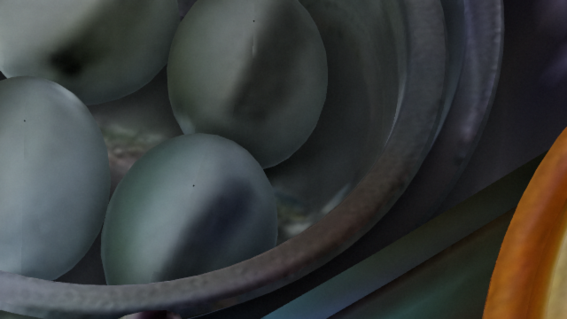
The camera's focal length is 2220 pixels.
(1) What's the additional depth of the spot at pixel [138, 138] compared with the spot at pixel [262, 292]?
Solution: 0.097 m
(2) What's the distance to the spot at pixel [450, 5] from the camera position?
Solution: 0.591 m
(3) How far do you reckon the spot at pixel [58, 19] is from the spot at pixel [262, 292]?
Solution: 0.110 m
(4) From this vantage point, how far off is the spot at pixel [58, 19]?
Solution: 0.581 m
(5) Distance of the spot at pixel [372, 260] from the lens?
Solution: 0.510 m
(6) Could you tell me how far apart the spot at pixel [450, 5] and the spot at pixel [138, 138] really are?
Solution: 0.093 m
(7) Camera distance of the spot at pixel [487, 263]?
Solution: 0.527 m
